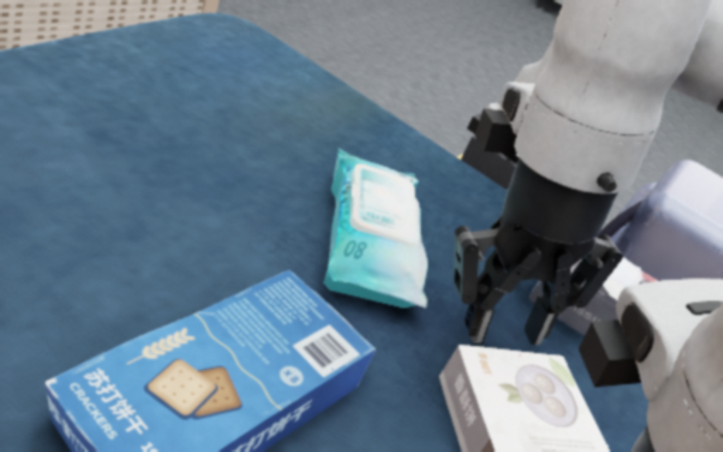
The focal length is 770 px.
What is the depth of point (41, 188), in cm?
64.7
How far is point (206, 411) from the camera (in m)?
0.477
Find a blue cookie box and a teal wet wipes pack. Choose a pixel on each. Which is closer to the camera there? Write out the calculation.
Blue cookie box: pixel (178, 387), depth ~ 48.4 cm
Teal wet wipes pack: pixel (383, 245), depth ~ 66.9 cm
Compare the depths: 48.4 < 66.9
Closer to the camera: blue cookie box
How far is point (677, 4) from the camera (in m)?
0.452
